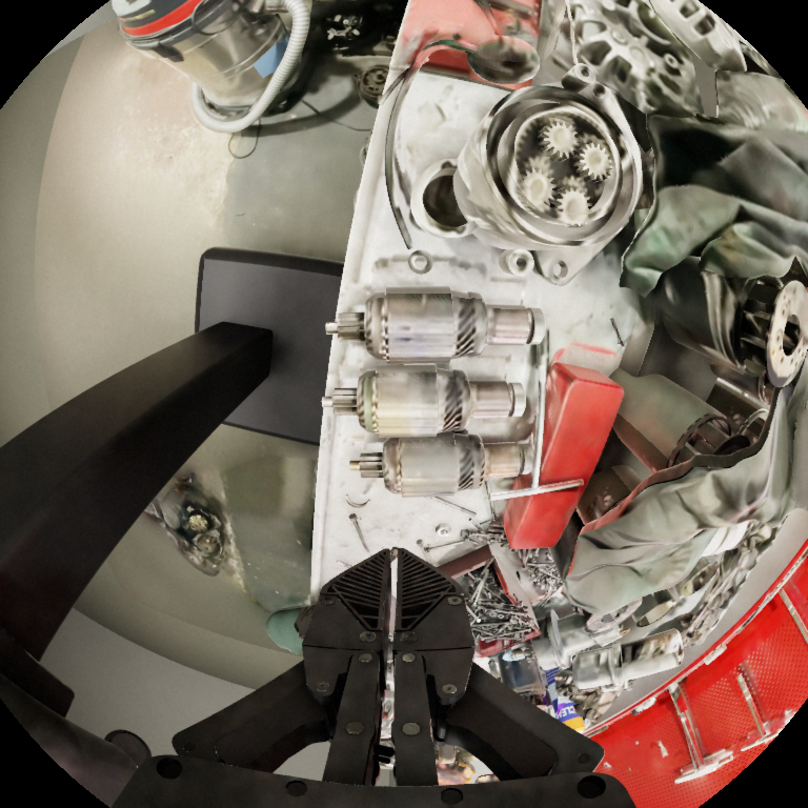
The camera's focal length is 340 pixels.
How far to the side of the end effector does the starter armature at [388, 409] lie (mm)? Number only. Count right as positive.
-6
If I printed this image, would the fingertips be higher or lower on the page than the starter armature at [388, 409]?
lower
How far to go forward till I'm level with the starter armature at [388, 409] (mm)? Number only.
96
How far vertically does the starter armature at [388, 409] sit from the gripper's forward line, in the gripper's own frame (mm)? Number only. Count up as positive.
74
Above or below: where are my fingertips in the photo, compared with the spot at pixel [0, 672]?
above
